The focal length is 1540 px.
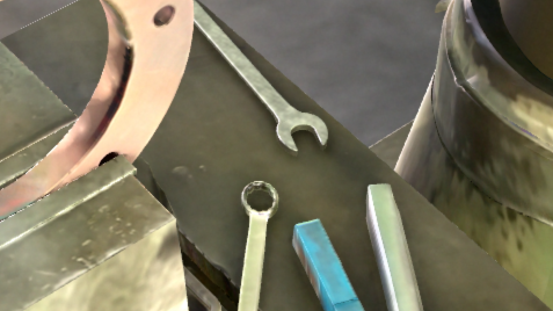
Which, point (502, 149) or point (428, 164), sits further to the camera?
point (428, 164)

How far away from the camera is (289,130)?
3.936 feet

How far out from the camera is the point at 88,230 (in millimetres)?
933

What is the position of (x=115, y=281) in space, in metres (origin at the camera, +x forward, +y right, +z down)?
(0.932, -0.097, 0.076)

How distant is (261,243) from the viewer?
1125 mm

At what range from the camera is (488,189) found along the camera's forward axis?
1349 millimetres

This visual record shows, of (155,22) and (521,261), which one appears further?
(521,261)

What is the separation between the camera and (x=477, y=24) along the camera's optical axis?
51.75 inches

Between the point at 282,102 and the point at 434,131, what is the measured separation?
0.839 feet

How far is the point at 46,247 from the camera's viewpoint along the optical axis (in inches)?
36.29

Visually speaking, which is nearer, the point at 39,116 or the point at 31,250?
the point at 31,250

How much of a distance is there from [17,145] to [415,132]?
596mm

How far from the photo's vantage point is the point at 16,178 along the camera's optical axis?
957 millimetres

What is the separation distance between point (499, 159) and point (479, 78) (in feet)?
0.235

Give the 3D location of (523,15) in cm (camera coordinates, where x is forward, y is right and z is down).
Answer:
(127.7, 20.4, -11.6)

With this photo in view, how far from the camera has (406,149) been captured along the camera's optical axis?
1.524m

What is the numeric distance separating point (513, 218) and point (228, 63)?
29.2cm
